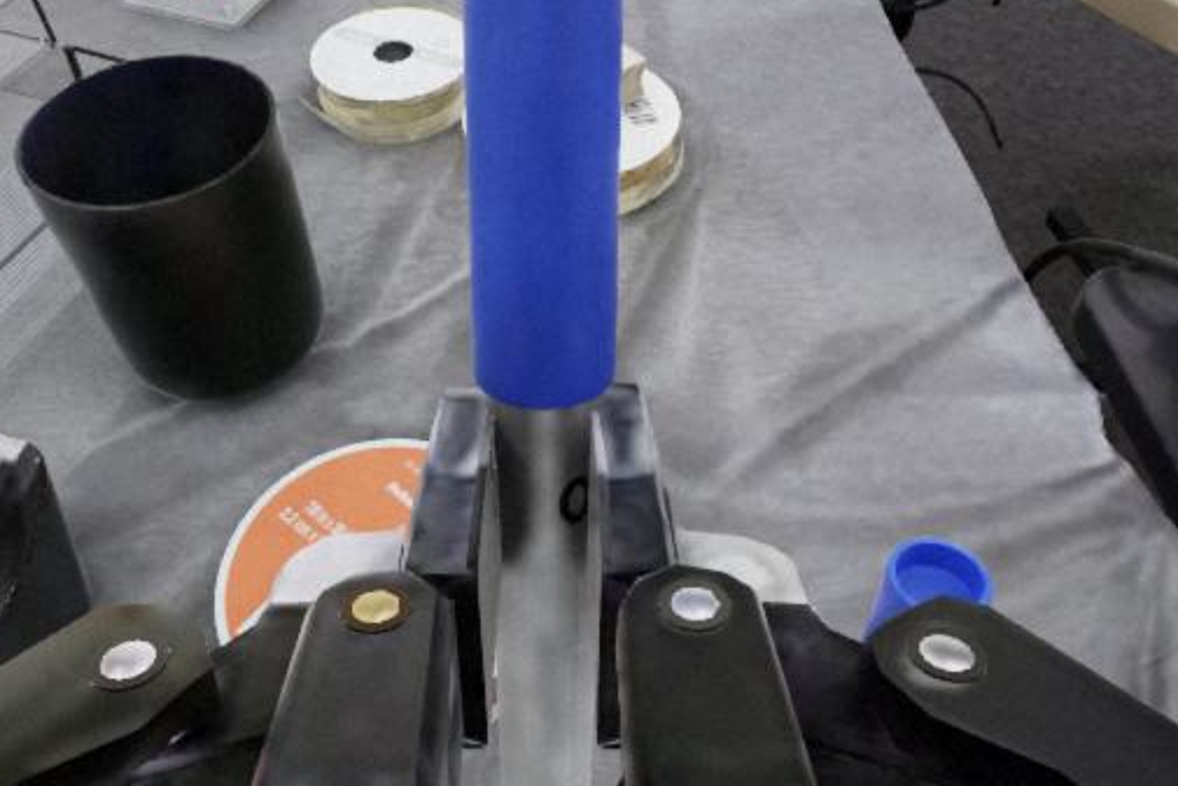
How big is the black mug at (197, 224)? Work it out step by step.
Real size ≈ 12.3 cm
Edges: (107, 67), (284, 376)
Size in the image = √((284 − 107)² + (376 − 67)²) = 356 px
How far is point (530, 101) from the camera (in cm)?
9.2
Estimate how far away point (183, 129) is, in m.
0.375
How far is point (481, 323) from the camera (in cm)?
10.8
